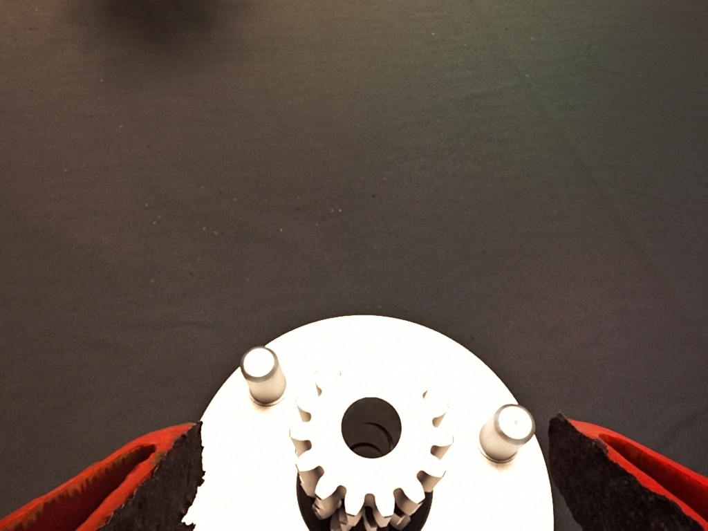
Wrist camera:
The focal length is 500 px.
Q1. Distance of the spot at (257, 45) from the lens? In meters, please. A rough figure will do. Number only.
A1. 0.34

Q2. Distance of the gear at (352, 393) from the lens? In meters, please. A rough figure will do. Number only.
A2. 0.13

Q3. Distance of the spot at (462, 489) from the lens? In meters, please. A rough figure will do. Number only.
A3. 0.18

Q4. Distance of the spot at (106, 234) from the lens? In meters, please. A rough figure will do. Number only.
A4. 0.26

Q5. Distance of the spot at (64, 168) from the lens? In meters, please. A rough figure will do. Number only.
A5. 0.28

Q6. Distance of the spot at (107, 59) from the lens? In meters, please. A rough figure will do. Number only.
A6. 0.33

